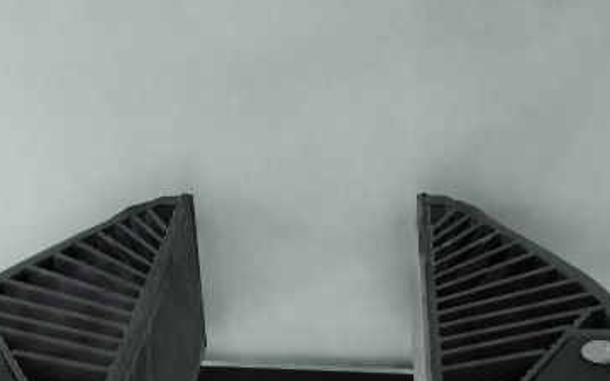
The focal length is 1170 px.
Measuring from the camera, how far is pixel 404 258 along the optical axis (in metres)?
0.18

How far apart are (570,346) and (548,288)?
0.54 inches

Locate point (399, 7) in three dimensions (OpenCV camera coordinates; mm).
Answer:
(13, -26, 163)

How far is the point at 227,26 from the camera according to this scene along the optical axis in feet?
0.54

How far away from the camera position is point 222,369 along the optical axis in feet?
0.61

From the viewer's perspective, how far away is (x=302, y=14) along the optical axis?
0.16m

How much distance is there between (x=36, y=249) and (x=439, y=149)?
63 millimetres

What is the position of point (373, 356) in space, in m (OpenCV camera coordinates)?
(0.011, 0.027, 0.187)

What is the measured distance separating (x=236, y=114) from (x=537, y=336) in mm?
60

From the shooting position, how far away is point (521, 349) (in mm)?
133

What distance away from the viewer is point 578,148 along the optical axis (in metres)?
0.17

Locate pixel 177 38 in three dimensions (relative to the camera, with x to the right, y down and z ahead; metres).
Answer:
(-0.018, -0.022, 0.167)

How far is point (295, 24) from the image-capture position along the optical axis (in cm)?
16.5

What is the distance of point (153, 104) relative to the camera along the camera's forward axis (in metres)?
0.17

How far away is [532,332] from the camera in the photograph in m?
0.13
